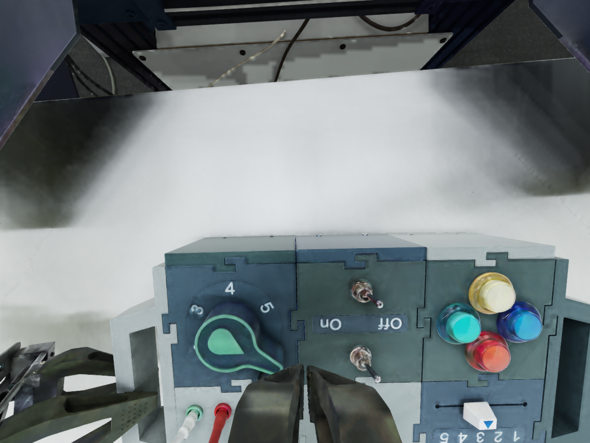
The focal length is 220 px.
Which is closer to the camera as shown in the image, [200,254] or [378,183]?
[200,254]

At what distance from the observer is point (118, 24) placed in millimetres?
257

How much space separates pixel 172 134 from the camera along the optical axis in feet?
0.776

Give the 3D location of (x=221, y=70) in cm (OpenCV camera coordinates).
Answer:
(-11.6, -23.7, 34.4)

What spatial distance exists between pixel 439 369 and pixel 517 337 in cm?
6.2

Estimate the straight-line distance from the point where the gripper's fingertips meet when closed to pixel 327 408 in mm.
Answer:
58

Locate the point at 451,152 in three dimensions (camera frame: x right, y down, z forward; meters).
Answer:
(0.172, -0.076, 0.240)

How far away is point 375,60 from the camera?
34.1 centimetres

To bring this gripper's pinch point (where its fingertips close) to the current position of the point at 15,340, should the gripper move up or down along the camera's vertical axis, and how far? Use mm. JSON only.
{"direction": "down", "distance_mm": 40}

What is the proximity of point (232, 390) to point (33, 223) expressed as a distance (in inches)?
11.18

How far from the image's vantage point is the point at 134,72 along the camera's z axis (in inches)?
13.77

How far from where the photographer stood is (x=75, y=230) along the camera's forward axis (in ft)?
0.805

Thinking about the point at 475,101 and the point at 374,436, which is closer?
the point at 374,436

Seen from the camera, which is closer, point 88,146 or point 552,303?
point 552,303

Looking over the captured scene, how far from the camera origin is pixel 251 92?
0.233m

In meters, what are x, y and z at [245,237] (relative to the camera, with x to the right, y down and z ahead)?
(-0.052, 0.017, 0.230)

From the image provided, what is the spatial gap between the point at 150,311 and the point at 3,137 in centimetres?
14.5

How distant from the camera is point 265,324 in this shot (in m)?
0.172

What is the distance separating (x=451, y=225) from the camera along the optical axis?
0.247m

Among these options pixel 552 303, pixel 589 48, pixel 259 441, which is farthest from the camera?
pixel 552 303

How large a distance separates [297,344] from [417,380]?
0.102 m

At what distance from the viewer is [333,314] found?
17.1 cm

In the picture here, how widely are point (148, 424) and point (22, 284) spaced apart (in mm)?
219

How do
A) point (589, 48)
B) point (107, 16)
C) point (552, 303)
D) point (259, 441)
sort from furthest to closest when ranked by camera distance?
point (107, 16) → point (552, 303) → point (589, 48) → point (259, 441)

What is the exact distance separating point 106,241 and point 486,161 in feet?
1.418

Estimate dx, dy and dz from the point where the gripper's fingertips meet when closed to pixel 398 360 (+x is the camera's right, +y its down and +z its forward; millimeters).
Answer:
(76, 11, 35)

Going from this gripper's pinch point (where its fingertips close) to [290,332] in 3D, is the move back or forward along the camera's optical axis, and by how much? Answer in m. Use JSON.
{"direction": "forward", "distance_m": 0.032}
